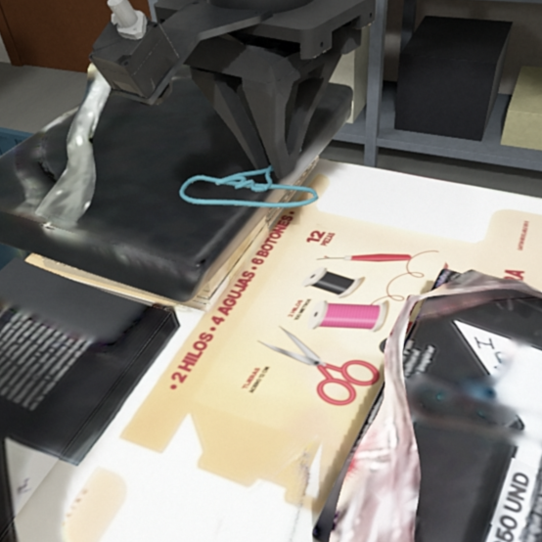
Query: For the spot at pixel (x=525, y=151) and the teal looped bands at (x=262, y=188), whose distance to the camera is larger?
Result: the spot at pixel (x=525, y=151)
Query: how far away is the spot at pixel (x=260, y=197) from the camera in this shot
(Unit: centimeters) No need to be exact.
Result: 42 cm
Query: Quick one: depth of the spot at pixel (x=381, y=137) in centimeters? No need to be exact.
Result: 207 cm
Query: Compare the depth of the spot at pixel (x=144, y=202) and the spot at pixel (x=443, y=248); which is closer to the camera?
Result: the spot at pixel (x=144, y=202)
